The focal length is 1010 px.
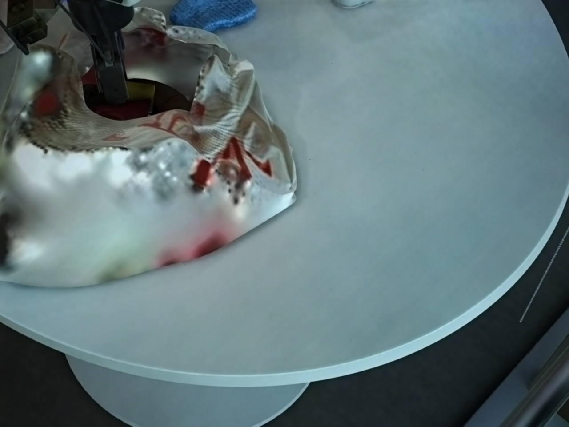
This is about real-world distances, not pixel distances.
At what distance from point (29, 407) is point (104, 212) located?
856mm

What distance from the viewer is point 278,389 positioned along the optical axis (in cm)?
191.6

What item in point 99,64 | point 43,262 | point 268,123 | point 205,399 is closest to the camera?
point 43,262

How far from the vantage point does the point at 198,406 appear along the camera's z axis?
1.872 m

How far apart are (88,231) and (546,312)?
1.283 meters

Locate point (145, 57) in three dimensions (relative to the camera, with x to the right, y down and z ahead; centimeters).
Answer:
(-18.6, -20.9, 135.6)

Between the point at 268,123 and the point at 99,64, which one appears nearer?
the point at 99,64

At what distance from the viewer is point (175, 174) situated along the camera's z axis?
113.3 centimetres

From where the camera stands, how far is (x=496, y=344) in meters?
2.058

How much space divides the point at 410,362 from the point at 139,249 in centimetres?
99.2

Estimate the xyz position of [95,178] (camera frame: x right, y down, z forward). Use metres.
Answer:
(-0.205, -0.038, 1.101)

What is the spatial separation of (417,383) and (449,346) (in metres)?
0.114

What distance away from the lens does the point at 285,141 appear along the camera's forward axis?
4.162ft

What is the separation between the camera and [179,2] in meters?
1.398

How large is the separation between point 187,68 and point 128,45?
85mm

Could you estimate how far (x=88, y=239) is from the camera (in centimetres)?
110.9

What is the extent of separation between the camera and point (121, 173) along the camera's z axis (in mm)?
1111

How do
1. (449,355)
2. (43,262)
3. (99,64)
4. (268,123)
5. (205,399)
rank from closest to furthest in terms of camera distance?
(43,262)
(99,64)
(268,123)
(205,399)
(449,355)

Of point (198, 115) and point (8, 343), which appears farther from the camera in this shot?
point (8, 343)

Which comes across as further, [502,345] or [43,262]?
[502,345]

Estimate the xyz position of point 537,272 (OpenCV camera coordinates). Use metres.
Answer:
(0.543, 0.126, 2.176)

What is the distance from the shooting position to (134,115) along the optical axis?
1.227 metres
